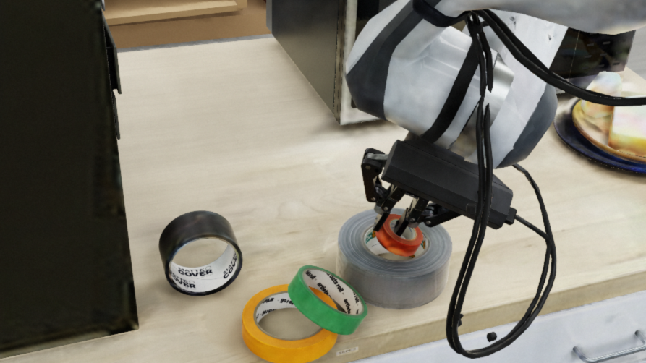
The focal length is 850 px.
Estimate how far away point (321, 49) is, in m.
1.319
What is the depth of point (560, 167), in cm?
128.7
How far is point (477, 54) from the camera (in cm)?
69.2
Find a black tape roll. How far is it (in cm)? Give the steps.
Pixel: (229, 262)
Endpoints: (190, 211), (211, 294)
Size in the image = sqrt((211 - 190)^2 + (294 - 211)^2) = 86 px
True size: about 10.0 cm
Distance from the camera = focal length * true size / size in the image = 850 * 10.0 / 86 = 98.8 cm
